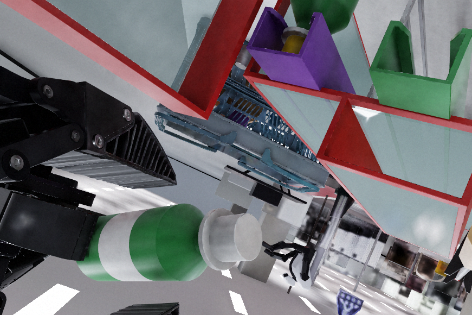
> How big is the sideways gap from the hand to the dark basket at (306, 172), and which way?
right: 1.9 inches
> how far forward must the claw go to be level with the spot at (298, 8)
about 0.8 inches
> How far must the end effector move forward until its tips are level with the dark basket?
about 16.5 inches
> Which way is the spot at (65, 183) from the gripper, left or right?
left
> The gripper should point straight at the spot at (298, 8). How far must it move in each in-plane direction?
right: 2.9 inches, up: 5.5 inches
